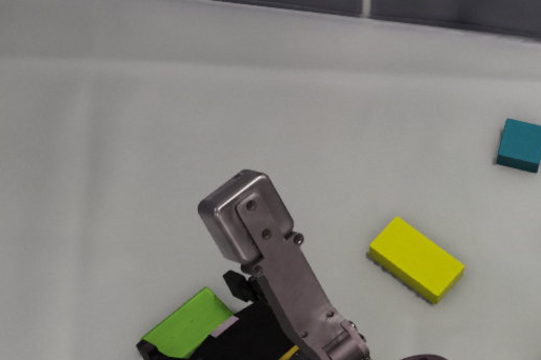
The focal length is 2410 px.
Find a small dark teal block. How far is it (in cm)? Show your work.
Pixel: (522, 153)
Edges: (516, 168), (527, 123)
Span in the image = sqrt((527 - 516)^2 + (168 - 123)^2) = 46 px
Actual span ≈ 3.3 cm
Distance from the camera = focal length * actual span / span in the image = 2410 * 3.3 / 46 = 172.9 cm
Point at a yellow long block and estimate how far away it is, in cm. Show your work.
Pixel: (422, 256)
Edges: (380, 233), (452, 286)
Span in the image = sqrt((452 - 380)^2 + (286 - 233)^2) = 89 px
Actual span ≈ 6.2 cm
Distance from the camera = focal length * actual span / span in the image = 2410 * 6.2 / 89 = 167.9 cm
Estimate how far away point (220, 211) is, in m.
1.378
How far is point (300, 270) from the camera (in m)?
1.405
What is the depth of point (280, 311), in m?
1.409
